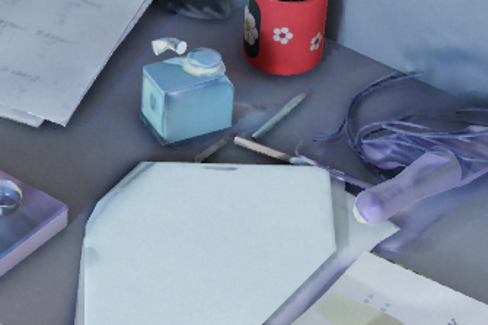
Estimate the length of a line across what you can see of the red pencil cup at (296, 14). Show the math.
Physical size ≈ 8.1 cm
Edges: (245, 12), (326, 16)
Apparent size = √((326 − 245)² + (16 − 12)²) = 81 px
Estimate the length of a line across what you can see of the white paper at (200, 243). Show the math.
Physical size ≈ 23.3 cm
Edges: (84, 243), (334, 243)
Apparent size = 334 − 84 = 250 px
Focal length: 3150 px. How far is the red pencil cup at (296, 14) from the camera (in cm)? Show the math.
Distance from the camera = focal length × physical size ÷ apparent size = 3150 × 8.1 ÷ 81 = 315.0 cm
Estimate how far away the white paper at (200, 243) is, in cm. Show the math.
Distance from the camera = focal length × physical size ÷ apparent size = 3150 × 23.3 ÷ 250 = 293.6 cm
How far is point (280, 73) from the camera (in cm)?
317.5
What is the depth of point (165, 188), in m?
3.004
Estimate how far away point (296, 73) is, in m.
3.178
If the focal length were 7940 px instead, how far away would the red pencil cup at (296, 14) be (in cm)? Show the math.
Distance from the camera = focal length × physical size ÷ apparent size = 7940 × 8.1 ÷ 81 = 794.0 cm
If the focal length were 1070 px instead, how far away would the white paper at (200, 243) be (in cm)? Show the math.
Distance from the camera = focal length × physical size ÷ apparent size = 1070 × 23.3 ÷ 250 = 99.7 cm
